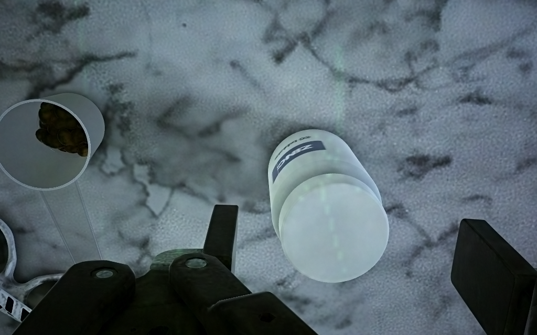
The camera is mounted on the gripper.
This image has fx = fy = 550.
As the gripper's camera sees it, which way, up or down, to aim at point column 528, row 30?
up

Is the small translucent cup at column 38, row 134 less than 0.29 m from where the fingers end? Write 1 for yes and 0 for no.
1

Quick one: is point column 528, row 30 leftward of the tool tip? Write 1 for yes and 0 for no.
0

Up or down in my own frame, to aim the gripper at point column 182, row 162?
down

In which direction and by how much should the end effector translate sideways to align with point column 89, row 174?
0.126 m to the left

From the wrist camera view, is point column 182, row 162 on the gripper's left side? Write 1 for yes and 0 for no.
1

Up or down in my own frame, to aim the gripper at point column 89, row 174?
down

